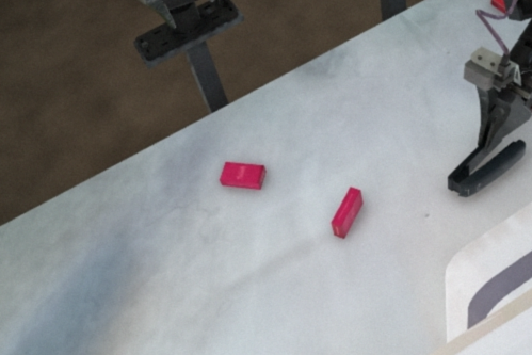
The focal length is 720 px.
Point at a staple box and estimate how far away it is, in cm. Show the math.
Position in the image: (247, 175)
Edge pixels: (221, 173), (264, 177)
Size in pixels = √((264 - 221)² + (177 - 173)²) = 43 px
Real size ≈ 7.0 cm
Depth = focal length × real size / size in pixels = 720 × 7.0 / 43 = 117.2 cm
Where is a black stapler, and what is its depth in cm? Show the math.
Position in the image: (500, 165)
Edge pixels: (472, 151), (498, 177)
Size in pixels = √((498 - 472)² + (177 - 151)²) = 37 px
Real size ≈ 5.2 cm
Depth = focal length × real size / size in pixels = 720 × 5.2 / 37 = 101.2 cm
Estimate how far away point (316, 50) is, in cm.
214.6
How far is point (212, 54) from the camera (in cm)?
222.7
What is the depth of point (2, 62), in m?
2.417
